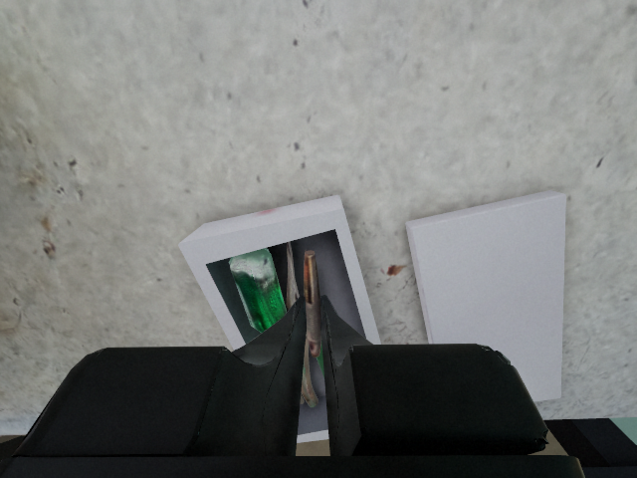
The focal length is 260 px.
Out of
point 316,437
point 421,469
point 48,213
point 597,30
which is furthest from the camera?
point 316,437

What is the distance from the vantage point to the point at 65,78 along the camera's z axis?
14.6 centimetres

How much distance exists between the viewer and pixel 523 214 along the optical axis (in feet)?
0.530

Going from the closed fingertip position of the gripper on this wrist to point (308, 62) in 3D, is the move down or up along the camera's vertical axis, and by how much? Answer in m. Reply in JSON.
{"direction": "up", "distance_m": 0.125}

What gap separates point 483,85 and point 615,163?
0.328 ft

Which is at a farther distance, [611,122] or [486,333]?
[486,333]

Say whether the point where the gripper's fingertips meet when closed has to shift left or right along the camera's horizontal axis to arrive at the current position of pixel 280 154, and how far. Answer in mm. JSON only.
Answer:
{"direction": "left", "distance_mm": 20}

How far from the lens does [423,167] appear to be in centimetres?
16.3

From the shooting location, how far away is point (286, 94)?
0.487 feet

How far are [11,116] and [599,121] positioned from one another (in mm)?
342

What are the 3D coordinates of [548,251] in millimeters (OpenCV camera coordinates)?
(149, 8, 171)

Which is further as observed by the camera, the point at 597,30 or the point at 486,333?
the point at 486,333

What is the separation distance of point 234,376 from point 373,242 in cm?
15.3

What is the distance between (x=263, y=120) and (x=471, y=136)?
0.404ft

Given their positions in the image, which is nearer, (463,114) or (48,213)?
(463,114)

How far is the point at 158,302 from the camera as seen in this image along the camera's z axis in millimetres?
202

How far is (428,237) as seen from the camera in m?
0.168

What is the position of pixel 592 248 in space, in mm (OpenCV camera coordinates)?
(190, 7, 183)

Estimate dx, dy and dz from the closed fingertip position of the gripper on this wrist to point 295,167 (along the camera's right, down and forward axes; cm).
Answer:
(-1.1, -7.3, 2.1)

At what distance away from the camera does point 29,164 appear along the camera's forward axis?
164 mm

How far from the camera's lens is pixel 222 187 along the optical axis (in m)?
0.169

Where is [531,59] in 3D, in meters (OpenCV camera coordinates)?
(0.115, -0.097, 0.142)

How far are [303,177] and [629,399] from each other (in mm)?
352

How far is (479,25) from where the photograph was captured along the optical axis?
0.136 m

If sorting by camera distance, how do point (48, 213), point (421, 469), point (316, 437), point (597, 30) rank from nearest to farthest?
point (421, 469), point (597, 30), point (48, 213), point (316, 437)

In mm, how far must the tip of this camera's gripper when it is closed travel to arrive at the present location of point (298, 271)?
43

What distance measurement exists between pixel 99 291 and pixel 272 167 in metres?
0.164
